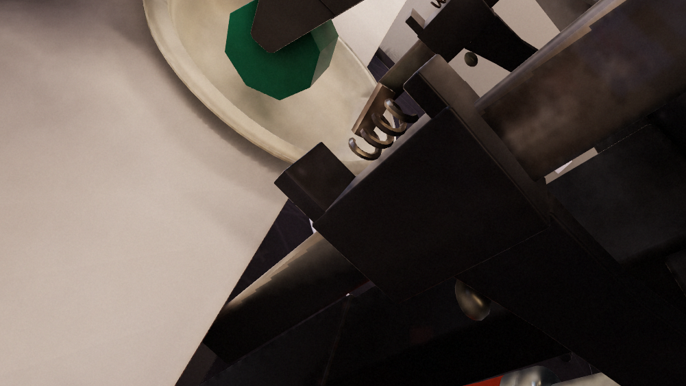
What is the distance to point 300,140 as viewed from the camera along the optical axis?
19.4 centimetres

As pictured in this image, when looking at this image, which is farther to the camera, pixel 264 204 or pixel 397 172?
pixel 264 204

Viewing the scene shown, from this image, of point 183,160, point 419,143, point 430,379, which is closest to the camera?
point 419,143

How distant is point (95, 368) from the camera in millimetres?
96

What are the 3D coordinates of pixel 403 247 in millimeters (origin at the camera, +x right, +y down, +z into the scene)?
(13, 11, 73)

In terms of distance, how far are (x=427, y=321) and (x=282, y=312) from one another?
114mm

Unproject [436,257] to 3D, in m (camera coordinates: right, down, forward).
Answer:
(0.019, 0.013, 0.071)

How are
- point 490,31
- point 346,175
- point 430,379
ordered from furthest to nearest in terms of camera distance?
point 490,31 → point 430,379 → point 346,175

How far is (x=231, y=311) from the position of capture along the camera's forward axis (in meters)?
0.125

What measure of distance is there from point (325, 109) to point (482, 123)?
173 millimetres

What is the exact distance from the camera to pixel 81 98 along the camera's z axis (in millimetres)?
134

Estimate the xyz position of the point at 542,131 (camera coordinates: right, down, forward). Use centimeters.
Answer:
(3.4, -1.1, 6.0)

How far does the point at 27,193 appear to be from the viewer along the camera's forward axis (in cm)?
10.8

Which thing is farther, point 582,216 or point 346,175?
point 582,216

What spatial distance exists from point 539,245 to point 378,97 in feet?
0.137

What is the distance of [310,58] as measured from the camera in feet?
0.502

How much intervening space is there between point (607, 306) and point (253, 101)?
168 millimetres

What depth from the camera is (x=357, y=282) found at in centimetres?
9.5

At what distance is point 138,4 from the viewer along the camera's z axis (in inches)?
6.97

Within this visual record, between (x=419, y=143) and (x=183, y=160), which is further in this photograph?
(x=183, y=160)

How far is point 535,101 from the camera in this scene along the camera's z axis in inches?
2.29

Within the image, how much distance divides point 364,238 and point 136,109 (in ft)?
0.378

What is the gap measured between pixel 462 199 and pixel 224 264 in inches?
3.81
